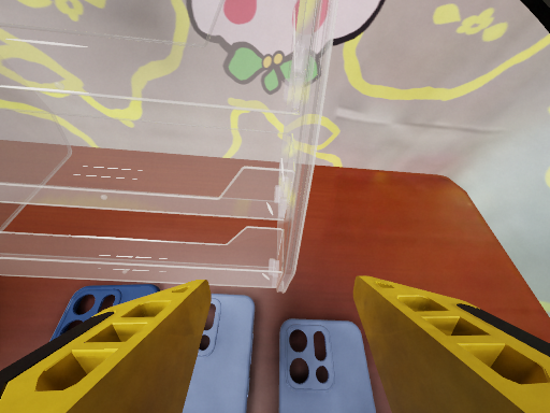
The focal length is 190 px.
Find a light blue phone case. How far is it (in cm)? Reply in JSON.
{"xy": [341, 383], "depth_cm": 14.8}
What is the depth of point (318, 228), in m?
0.234
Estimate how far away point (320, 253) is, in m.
0.217
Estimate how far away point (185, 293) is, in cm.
7.6
